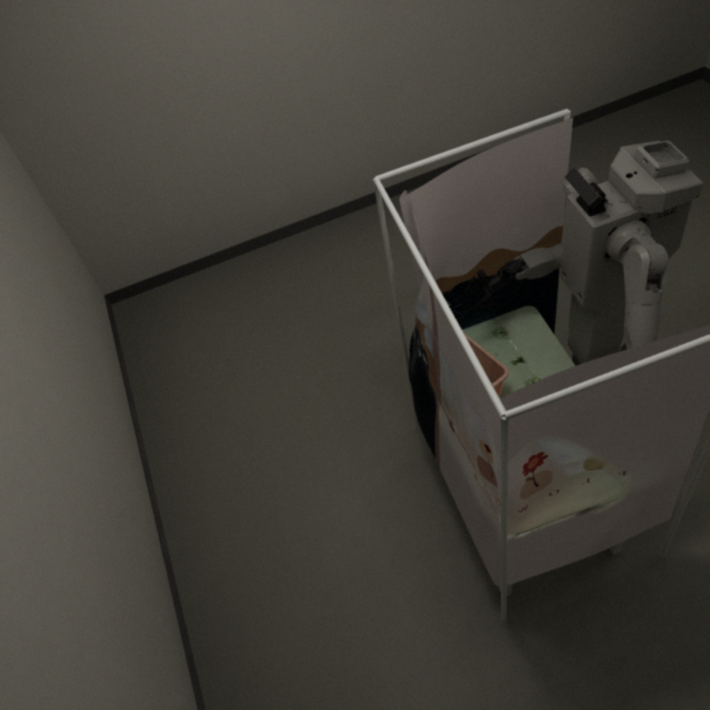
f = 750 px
Q1. Is point (149, 527) at less than 9ft from the camera? Write 1 for yes and 0 for no.
A1. 0

Q2. What's the distance from my viewpoint to point (421, 558)?
A2. The camera is 11.7ft from point (421, 558).

Q3. Can you tell if point (11, 672) is closer to the camera than point (426, 163)? Write 1 for yes and 0 for no.
A3. 1

Q4. Point (584, 264) vs point (470, 703): is the first one nearer the camera? Write 1 for yes and 0 for no.
A4. 1

